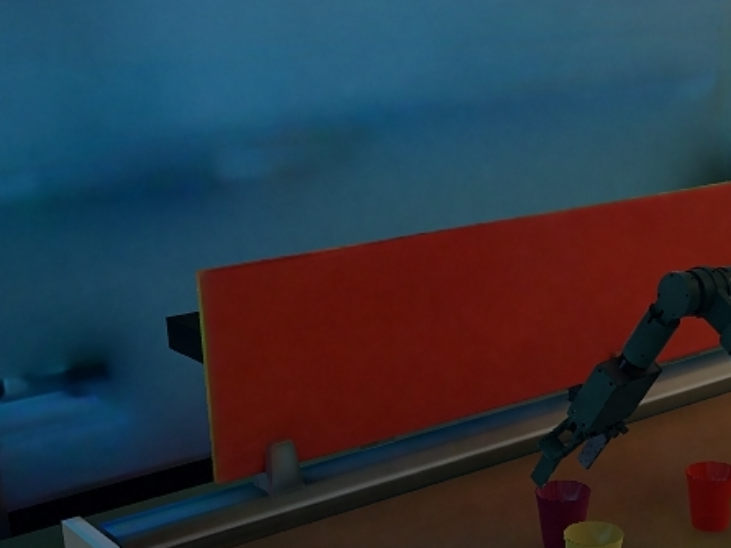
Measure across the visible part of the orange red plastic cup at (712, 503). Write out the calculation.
True span ≈ 10.6 cm
Endpoints: (712, 461), (712, 531)
Span in the image = 531 - 461 = 70 px
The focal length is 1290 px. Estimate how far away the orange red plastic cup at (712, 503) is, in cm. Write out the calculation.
Distance = focal length · true span / span in the image = 1290 · 10.6 / 70 = 195.3 cm
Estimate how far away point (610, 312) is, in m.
2.254
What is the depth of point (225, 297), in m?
1.758
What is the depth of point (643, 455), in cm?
213.7
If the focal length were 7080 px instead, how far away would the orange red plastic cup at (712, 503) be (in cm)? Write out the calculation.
Distance = focal length · true span / span in the image = 7080 · 10.6 / 70 = 1072.1 cm
